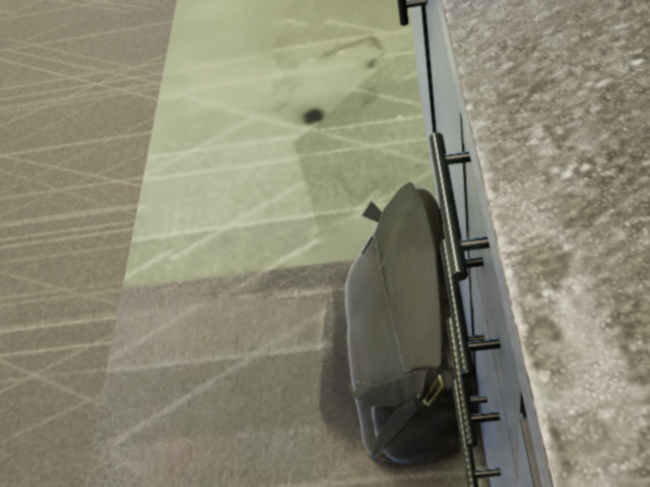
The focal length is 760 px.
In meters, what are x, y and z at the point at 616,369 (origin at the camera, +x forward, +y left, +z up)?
(0.367, -0.141, -0.061)

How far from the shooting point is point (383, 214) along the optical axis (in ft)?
4.326

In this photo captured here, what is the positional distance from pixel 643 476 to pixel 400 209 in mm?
968

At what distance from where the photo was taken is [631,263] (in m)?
0.405

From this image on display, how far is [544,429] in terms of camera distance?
1.161ft

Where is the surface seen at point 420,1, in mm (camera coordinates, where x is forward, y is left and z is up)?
(1039, -131, 331)

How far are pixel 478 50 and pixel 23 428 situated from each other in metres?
1.218

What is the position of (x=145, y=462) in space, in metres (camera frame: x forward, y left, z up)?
(1.341, 0.316, -0.386)

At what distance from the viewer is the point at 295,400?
4.502 feet

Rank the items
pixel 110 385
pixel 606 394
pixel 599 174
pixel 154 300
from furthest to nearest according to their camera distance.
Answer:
pixel 154 300 > pixel 110 385 > pixel 599 174 > pixel 606 394

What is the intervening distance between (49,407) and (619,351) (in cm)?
129.8

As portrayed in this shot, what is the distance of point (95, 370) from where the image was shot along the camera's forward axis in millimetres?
1490

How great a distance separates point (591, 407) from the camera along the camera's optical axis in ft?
1.170

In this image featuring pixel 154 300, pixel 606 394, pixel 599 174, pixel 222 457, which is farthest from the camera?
pixel 154 300

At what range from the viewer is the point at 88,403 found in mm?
1443

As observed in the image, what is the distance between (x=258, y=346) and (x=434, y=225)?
0.443 m

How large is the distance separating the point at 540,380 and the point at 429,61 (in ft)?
2.881

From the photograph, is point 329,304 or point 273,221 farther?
point 273,221

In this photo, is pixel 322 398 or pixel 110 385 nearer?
pixel 322 398

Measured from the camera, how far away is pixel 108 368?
1486mm

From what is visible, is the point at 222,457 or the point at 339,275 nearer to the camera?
the point at 222,457

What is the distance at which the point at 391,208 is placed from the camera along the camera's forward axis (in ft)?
4.292

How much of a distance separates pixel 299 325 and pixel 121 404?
36.5 centimetres
